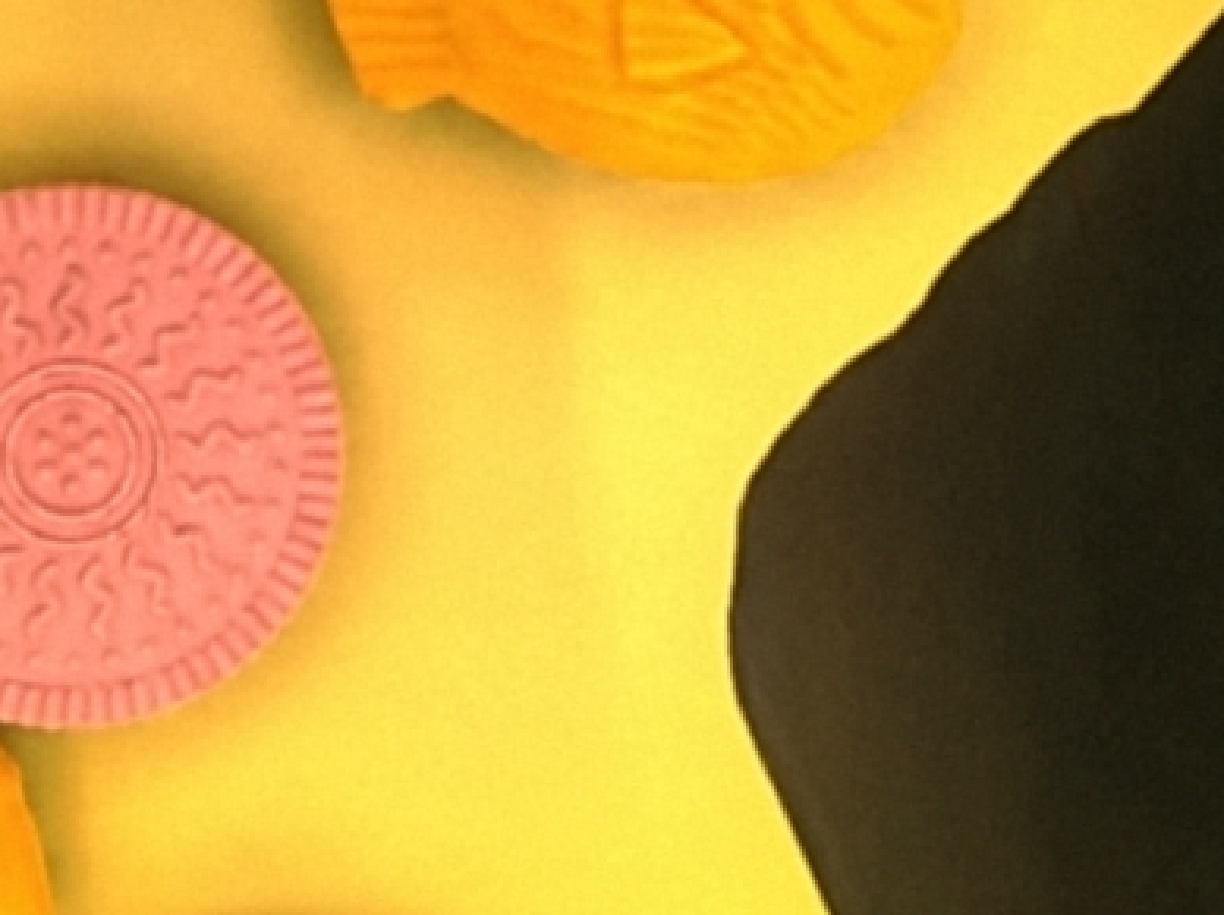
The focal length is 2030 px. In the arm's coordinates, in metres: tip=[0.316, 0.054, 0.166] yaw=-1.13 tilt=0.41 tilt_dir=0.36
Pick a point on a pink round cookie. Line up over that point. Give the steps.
Pink round cookie: pixel (95, 488)
Where the gripper would land: (209, 354)
Gap right in the image ≈ -0.010 m
Gap up in the image ≈ -0.011 m
Image right, in the arm's axes = (cos(yaw), sin(yaw)) = (cos(-1.13), sin(-1.13)) = (0.427, -0.904)
Image up, in the arm's axes = (-sin(yaw), cos(yaw)) = (0.904, 0.427)
Move = gap right · image right + gap up · image up = -0.010 · (0.427, -0.904) + (-0.011) · (0.904, 0.427) = (-0.014, 0.004) m
Goal = tip + move = (0.316, 0.054) + (-0.014, 0.004) = (0.302, 0.058) m
Length of the move = √((-0.014)² + 0.004²) = 0.015 m
Lined up already (within 0.02 m)? 0.015 < 0.02, so yes
